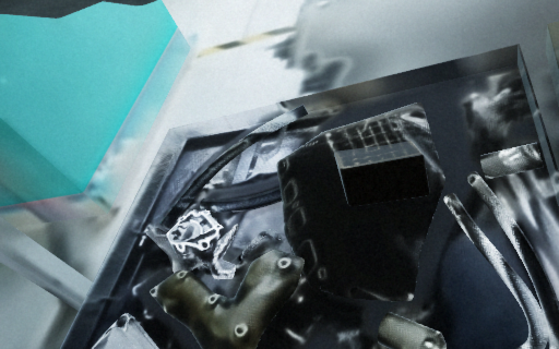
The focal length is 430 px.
Input: What's the z-distance of the black boxy engine component @ (365, 203) from the camera (mm)? Leave out the unit.
Output: 562
Input: In this photo, does the silver metal pipes @ (549, 315) lie less than 200mm from the point the shot was taken from?
Output: No
Input: ok so the silver pump housing @ (195, 232) and point (524, 339), which one is further away from the camera in this shot
Output: silver pump housing @ (195, 232)
